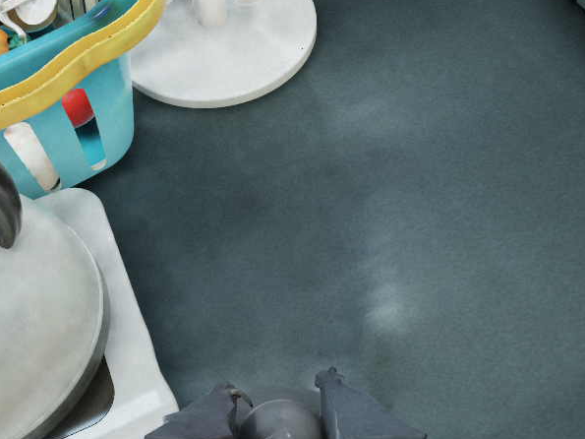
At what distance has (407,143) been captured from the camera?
401 millimetres

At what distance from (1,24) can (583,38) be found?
376 mm

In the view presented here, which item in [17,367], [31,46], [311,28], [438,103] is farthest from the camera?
[311,28]

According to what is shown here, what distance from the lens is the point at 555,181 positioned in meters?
0.382

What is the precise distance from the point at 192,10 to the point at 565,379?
12.75 inches

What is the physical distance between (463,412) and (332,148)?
0.169 meters

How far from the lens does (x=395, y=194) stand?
382 millimetres

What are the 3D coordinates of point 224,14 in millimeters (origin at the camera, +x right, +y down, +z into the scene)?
(-45, -135, 442)

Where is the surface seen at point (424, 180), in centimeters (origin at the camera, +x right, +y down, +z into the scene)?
(7.6, -2.2, 38.6)

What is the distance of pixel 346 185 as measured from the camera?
1.269ft

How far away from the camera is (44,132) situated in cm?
33.1

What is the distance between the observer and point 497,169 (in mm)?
388

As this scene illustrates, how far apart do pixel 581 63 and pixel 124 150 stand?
29.2 cm

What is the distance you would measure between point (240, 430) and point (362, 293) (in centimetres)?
21.4

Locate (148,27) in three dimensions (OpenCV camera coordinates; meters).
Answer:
(-0.063, -0.085, 0.295)

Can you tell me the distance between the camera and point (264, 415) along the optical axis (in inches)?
5.52

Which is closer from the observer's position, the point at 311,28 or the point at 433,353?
the point at 433,353

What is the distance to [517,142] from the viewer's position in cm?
39.8

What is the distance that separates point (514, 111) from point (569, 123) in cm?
3.3

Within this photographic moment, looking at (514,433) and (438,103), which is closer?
(514,433)

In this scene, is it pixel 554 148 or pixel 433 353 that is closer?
pixel 433 353

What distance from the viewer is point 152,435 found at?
12.0cm

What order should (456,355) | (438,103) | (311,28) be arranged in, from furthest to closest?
1. (311,28)
2. (438,103)
3. (456,355)
